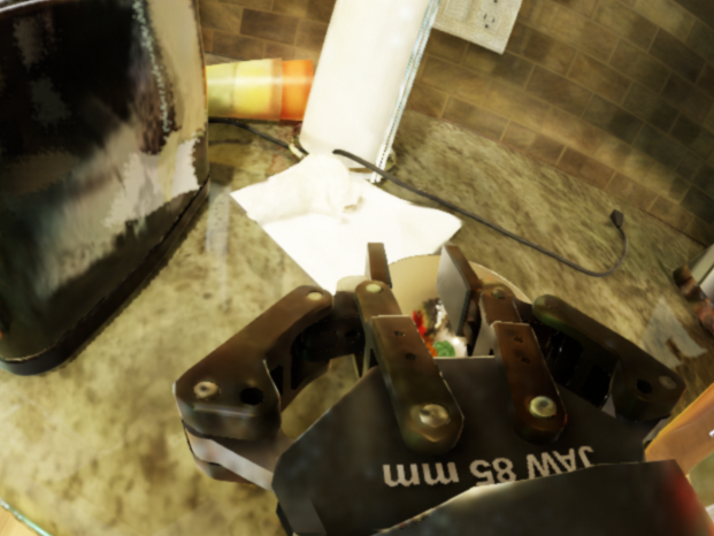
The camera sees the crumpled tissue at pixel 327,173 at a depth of 34.0 cm.
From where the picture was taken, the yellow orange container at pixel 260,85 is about 39.0 cm away.
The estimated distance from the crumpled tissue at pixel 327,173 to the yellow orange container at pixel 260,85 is 14.6 cm.
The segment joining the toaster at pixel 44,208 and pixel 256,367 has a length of 14.6 cm.
